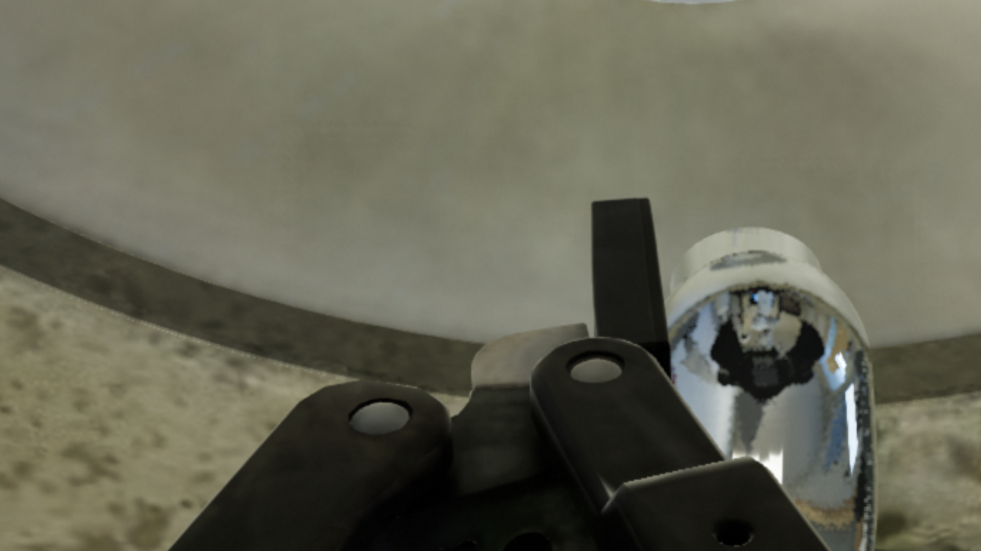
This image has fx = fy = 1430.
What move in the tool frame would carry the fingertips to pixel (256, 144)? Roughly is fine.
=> Left by 10 cm, down by 4 cm and forward by 14 cm
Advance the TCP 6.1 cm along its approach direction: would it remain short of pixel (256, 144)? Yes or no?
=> Yes
